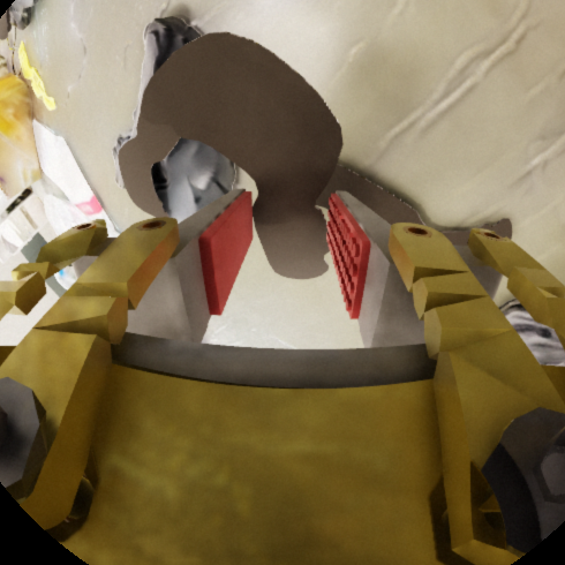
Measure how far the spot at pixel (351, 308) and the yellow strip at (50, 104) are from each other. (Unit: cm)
about 40.6 cm

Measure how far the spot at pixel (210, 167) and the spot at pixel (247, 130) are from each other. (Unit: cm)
about 10.1 cm

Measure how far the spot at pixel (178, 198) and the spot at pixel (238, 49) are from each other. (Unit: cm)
about 15.1 cm

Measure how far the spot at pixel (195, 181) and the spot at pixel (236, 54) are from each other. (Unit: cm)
about 12.4 cm

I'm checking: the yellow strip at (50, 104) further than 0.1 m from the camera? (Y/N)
Y

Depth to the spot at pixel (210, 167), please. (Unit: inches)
about 6.4 in

